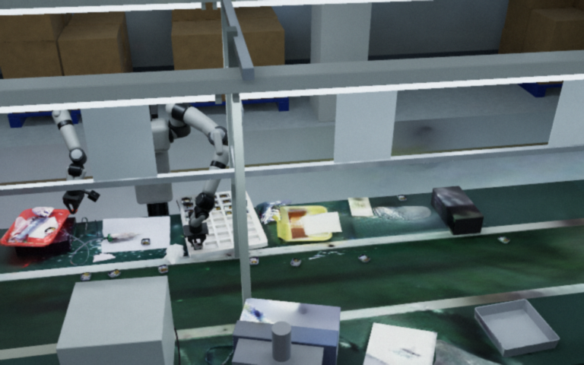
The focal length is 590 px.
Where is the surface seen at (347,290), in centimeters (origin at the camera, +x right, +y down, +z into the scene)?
(22.5, 43.7, 239.0)

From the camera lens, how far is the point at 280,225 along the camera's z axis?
2.780m

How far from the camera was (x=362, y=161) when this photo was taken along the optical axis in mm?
2182

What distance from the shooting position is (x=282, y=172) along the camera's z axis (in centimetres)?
214.3

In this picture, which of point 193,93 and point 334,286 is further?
point 334,286

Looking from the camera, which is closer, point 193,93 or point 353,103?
point 193,93

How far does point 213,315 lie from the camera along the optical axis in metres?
2.264

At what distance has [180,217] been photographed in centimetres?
283.6

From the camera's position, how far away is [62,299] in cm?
233.3

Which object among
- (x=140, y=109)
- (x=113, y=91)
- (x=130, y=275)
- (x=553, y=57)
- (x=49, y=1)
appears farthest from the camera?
(x=130, y=275)

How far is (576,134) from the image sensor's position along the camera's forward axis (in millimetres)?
2292

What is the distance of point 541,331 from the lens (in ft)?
7.174

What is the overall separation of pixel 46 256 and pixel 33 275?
131mm

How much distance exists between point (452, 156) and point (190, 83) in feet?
3.896

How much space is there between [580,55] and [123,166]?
1.451m

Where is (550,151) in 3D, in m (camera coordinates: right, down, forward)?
(0.999, -0.119, 2.296)

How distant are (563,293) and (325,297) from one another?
37.67 inches
